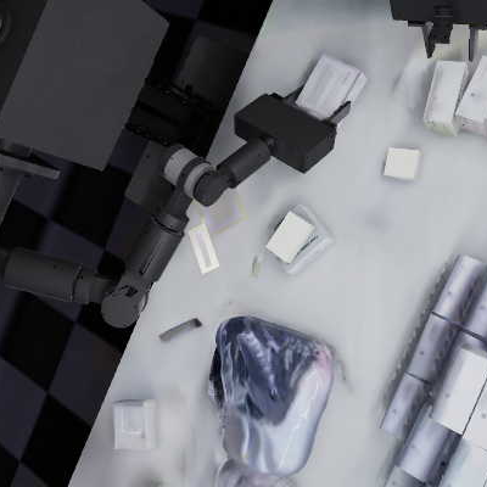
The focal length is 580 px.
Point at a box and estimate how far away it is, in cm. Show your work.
Location: (322, 95)
Opposite edges: (316, 116), (346, 64)
Span in pixels = sqrt((346 - 316)**2 + (116 - 64)**2) = 60 px
Real span ~ 10.2 cm
Depth = focal length * real span / span in pixels = 580 * 10.2 / 60 = 98.6 cm
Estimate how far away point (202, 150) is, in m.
1.693
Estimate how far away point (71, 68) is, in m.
0.893
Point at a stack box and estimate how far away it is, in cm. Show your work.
Location: (458, 283)
Opposite edges: (446, 317), (473, 258)
Span in pixels = sqrt((473 - 446)**2 + (317 - 258)**2) = 65 px
Real span ~ 9.8 cm
Depth = focal length * real span / span in pixels = 580 * 9.8 / 65 = 87.4 cm
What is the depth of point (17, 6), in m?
0.836
